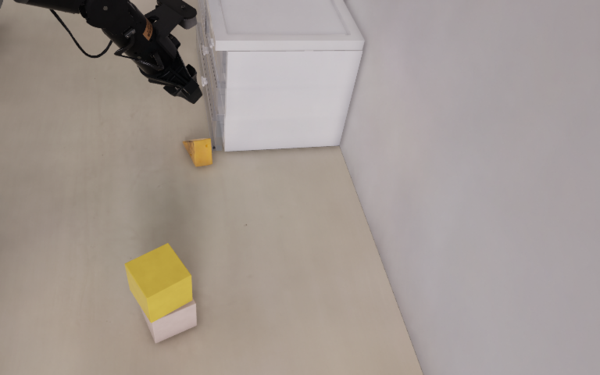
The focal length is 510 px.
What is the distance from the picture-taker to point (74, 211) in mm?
823

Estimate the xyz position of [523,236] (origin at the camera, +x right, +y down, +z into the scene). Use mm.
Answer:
(213, 46, 484)

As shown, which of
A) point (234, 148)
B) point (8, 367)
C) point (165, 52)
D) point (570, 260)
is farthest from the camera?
point (234, 148)

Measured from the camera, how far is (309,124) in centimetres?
95.6

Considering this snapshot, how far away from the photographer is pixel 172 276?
2.055ft

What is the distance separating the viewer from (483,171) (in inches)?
21.35

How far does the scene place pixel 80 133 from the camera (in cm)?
94.6

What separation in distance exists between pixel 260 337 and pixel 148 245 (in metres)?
0.23

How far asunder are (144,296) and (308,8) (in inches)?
22.62

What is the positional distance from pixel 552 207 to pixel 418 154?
0.843 ft

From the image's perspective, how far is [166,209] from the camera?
849 millimetres

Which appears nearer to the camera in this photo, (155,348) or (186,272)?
(186,272)

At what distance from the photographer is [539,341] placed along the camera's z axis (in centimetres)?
47.2

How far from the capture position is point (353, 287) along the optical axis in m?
0.79

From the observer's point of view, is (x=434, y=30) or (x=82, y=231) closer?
(x=434, y=30)

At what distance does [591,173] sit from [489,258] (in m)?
0.17

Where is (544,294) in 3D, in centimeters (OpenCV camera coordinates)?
(22.1, 9.6, 46.1)
